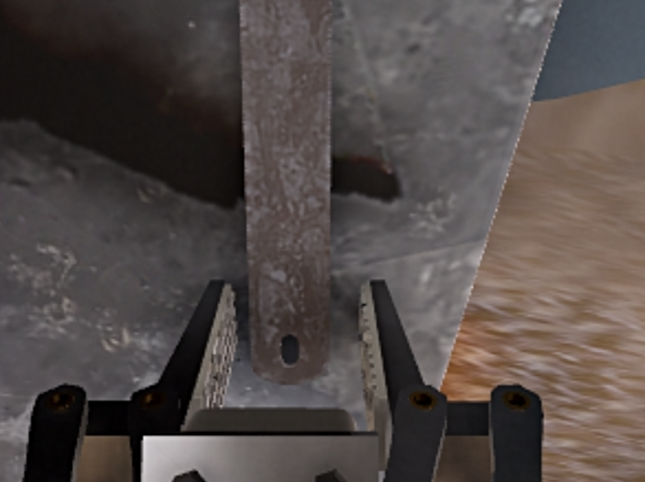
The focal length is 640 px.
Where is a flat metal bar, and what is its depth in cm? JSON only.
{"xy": [298, 271], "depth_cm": 19.2}
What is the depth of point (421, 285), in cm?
19.9
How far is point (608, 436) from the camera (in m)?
0.865
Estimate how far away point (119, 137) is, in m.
0.184
